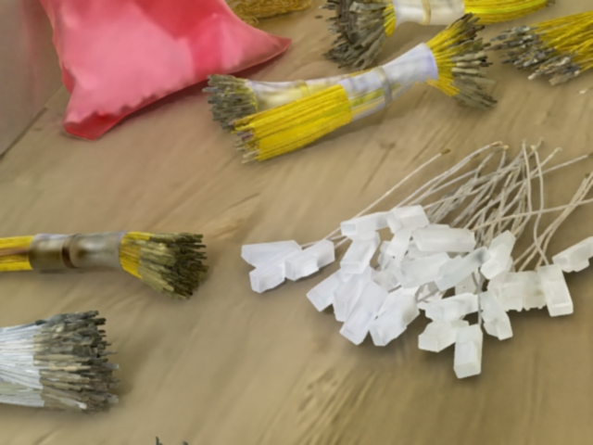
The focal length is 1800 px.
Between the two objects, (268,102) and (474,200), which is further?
(268,102)

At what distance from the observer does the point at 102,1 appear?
3.250 feet

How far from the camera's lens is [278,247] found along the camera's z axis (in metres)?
0.811

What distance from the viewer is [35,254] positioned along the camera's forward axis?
0.829 m

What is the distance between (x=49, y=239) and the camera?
2.719ft

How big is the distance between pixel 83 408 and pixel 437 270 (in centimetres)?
15.5

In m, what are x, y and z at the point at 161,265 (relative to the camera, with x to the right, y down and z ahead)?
(-0.059, 0.019, 0.792)

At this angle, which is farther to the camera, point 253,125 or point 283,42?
point 283,42

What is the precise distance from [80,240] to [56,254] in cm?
1.4

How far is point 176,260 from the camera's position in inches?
31.09

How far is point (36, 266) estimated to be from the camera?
0.833m

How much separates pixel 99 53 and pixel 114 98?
2.7 centimetres

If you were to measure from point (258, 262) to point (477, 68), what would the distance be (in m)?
0.190

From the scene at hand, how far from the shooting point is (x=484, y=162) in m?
0.861

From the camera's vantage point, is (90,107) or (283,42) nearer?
(90,107)

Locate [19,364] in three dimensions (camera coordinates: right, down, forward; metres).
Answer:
(-0.110, 0.056, 0.716)

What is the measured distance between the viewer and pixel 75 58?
3.259 ft
